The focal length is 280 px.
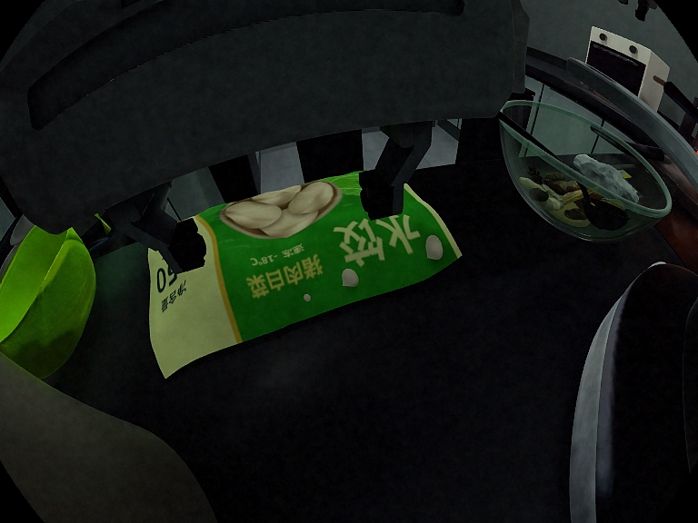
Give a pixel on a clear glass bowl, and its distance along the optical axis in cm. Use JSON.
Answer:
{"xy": [590, 202], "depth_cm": 14.2}

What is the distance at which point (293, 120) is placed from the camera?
72mm

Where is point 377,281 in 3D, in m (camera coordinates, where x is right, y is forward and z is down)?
(0.020, 0.190, 0.014)

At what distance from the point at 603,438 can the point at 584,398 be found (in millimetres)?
35

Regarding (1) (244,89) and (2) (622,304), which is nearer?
(1) (244,89)

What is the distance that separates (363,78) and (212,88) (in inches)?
1.69

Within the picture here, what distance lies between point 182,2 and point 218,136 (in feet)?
0.141

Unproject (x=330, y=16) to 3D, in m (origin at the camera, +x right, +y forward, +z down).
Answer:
(-0.005, 0.054, -0.066)

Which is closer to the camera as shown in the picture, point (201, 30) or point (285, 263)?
point (201, 30)

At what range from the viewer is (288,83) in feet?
0.212

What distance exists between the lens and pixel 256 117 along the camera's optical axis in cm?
6.8

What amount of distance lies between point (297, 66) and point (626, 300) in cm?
21.0

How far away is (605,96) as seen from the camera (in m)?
0.101

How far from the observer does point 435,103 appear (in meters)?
0.079

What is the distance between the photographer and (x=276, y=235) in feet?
0.623

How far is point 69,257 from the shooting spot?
0.506 feet

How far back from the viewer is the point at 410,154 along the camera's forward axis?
10.0 centimetres

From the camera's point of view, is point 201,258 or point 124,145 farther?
point 201,258
